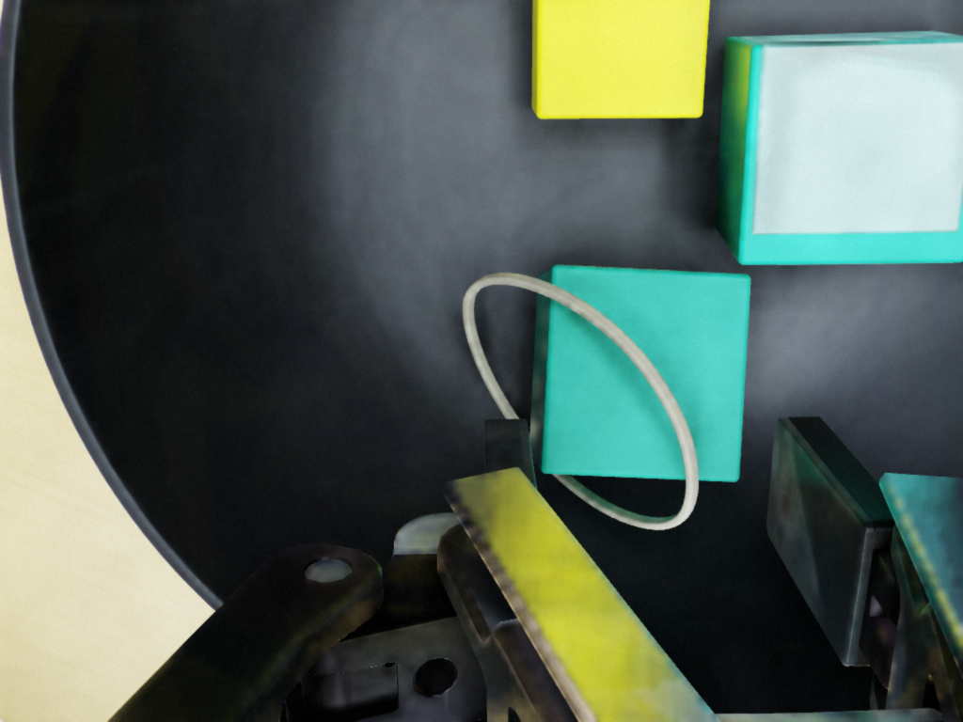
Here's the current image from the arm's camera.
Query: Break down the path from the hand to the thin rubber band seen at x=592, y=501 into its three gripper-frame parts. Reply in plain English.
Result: 0.3in left, 0.5in down and 0.5in forward to reach the thin rubber band seen at x=592, y=501.
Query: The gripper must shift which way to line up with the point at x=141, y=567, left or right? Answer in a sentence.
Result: I'm going with left.
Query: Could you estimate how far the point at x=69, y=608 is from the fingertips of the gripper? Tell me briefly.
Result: 5.1in away.
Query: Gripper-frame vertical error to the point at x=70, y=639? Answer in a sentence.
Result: In the end effector's frame, the vertical correction needed to align with the point at x=70, y=639 is 2.2in down.
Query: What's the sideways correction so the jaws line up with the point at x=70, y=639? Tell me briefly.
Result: Close to 4.5in left.
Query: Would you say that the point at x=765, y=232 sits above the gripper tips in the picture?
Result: Yes.
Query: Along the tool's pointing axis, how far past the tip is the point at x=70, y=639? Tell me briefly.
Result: 1.5in or so.
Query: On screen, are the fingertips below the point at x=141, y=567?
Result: No.
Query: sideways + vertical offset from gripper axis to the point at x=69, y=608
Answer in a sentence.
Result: To center the point at x=69, y=608 on the tool axis, the gripper moves 4.5in left and 1.9in down.
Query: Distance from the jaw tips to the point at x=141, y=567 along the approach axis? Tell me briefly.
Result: Something like 1.5in.
